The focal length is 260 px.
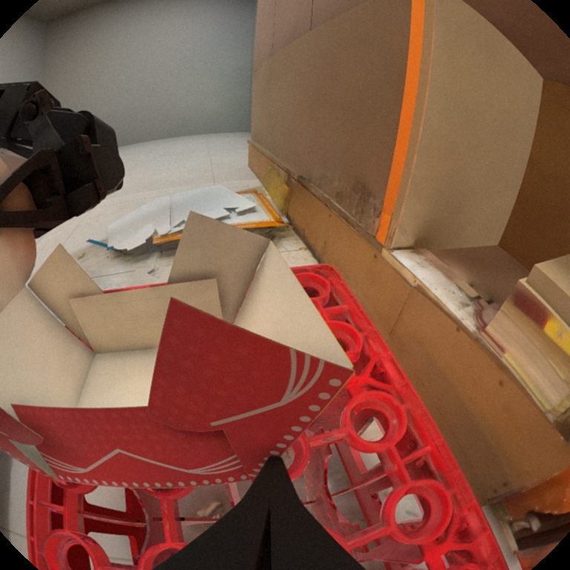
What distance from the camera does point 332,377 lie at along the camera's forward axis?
67 millimetres

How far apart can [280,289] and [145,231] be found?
2.307 ft

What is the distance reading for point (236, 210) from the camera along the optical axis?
2.531 feet

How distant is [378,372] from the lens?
0.580ft

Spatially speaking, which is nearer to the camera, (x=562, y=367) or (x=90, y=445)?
(x=90, y=445)

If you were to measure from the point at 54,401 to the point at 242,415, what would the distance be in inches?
5.15

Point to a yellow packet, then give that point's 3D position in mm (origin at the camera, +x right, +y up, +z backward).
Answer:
[269,179], at (-62, 431, -999)

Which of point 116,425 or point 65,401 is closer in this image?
point 116,425

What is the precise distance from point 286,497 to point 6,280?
19.6 centimetres

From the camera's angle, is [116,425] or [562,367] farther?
[562,367]

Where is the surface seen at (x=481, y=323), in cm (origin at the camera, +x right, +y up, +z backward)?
(23.9, -4.7, -25.1)

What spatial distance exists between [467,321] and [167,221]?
2.524 feet

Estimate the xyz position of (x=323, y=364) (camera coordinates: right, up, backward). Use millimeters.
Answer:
(10, -21, -65)

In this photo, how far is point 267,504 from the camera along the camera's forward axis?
0.048 meters

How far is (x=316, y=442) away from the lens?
133 millimetres

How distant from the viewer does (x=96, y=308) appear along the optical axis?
0.462 ft

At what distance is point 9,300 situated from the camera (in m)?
0.098

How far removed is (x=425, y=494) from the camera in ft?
0.343
